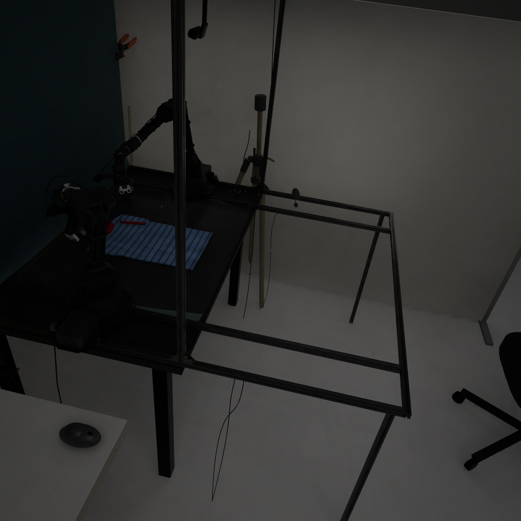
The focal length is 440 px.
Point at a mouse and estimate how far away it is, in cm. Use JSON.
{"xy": [92, 437], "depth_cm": 109.1}
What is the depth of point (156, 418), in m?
1.561
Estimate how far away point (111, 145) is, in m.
2.141
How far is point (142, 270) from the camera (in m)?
1.671
